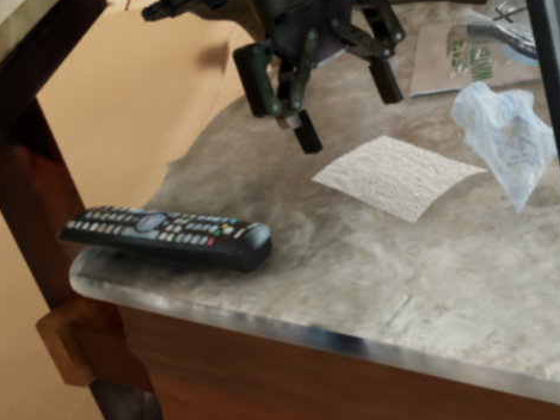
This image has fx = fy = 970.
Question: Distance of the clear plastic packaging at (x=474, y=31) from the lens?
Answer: 0.833 m

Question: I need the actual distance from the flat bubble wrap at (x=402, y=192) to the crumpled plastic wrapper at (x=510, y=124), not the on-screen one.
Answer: 0.101 m

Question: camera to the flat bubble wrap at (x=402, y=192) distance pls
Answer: 0.769 m

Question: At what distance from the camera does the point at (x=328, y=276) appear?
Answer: 0.721 m

